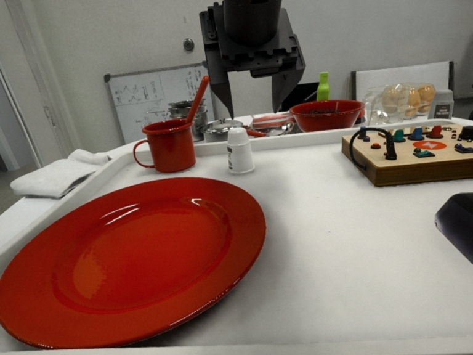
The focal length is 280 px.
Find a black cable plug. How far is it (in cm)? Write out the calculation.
Pixel: (392, 146)
Endpoints: (387, 133), (392, 157)
Apparent size = sqrt((392 - 387)^2 + (157 - 133)^2) = 25 px
Real size ≈ 3.3 cm
Depth = focal length * real size / apparent size = 280 * 3.3 / 25 = 37.0 cm
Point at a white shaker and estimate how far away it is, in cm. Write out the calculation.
Pixel: (242, 164)
Endpoints: (238, 127), (242, 174)
Apparent size = sqrt((242 - 238)^2 + (174 - 127)^2) = 47 px
Real size ≈ 7.5 cm
Depth = focal length * real size / apparent size = 280 * 7.5 / 47 = 44.7 cm
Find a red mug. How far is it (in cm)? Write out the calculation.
Pixel: (170, 157)
Endpoints: (133, 149), (193, 144)
Apparent size = sqrt((193 - 133)^2 + (149 - 144)^2) = 60 px
Real size ≈ 10.5 cm
Depth = focal length * real size / apparent size = 280 * 10.5 / 60 = 49.0 cm
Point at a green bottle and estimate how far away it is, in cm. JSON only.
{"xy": [321, 93], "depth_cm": 71.2}
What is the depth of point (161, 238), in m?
0.313
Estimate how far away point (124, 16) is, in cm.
143.7
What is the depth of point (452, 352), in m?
0.148
